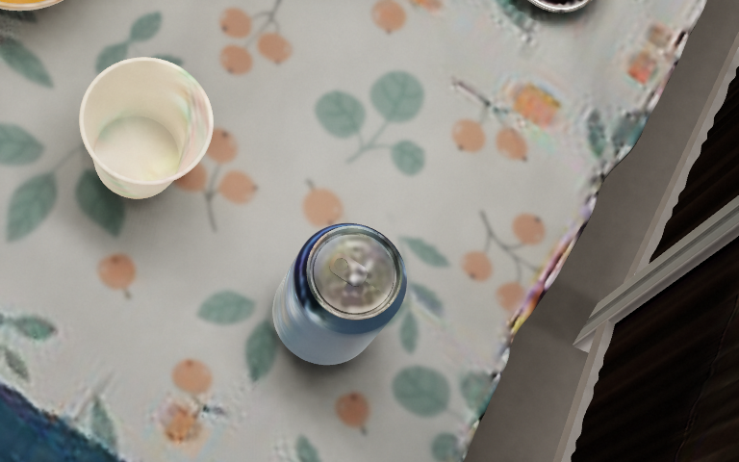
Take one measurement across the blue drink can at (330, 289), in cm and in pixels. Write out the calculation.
Physical size ≈ 6.4 cm
Edge pixels: (290, 265), (386, 323)
Size in the image = √((386 − 290)² + (323 − 265)²) = 112 px
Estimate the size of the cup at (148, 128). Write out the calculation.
Physical size ≈ 7.8 cm
Edge pixels: (105, 69), (182, 176)
Size in the image = √((182 − 105)² + (176 − 69)²) = 132 px
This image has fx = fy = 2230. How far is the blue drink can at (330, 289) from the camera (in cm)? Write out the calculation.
Depth = focal length × physical size / size in the image = 2230 × 6.4 / 112 = 127.4 cm
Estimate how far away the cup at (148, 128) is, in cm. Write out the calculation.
Depth = focal length × physical size / size in the image = 2230 × 7.8 / 132 = 131.8 cm
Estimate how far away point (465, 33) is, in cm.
143.3
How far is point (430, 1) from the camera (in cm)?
143.5
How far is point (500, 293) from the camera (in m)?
1.396
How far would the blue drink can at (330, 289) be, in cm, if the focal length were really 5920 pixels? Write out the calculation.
Depth = focal length × physical size / size in the image = 5920 × 6.4 / 112 = 338.3 cm
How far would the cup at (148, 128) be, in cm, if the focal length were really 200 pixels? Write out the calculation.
Depth = focal length × physical size / size in the image = 200 × 7.8 / 132 = 11.8 cm
